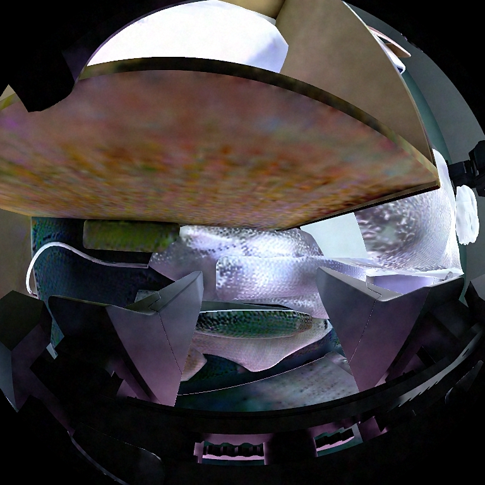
(1) Where does point (324, 263) sit, left or right, with respect to the gripper?
Solution: right
(2) right shift needed to reach point (304, 268)?
Solution: yes
(3) For the next grasp on point (308, 261), shift left or shift right?
Solution: right
(4) What's the depth of point (308, 261) in this frame? Measure in cm. Don't use digits.
Solution: twelve centimetres
